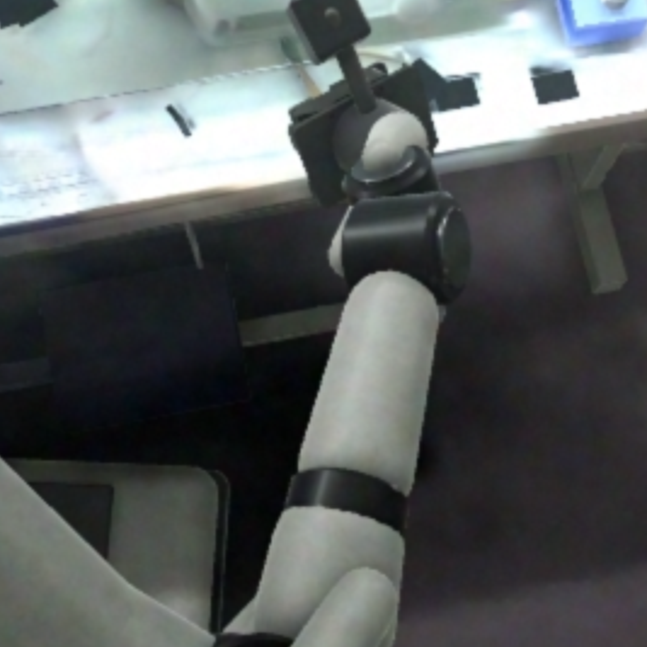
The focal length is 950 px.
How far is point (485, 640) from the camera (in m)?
1.465
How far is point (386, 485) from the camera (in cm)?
47.2
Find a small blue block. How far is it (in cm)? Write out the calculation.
Position in the image: (633, 20)
Endpoints: (559, 15), (646, 2)
Apparent size = sqrt((646 - 559)**2 + (15 - 2)**2) = 88 px
Actual size ~ 7.5 cm
Depth = focal length * actual size / apparent size = 950 * 7.5 / 88 = 81.0 cm
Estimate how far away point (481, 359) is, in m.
1.564
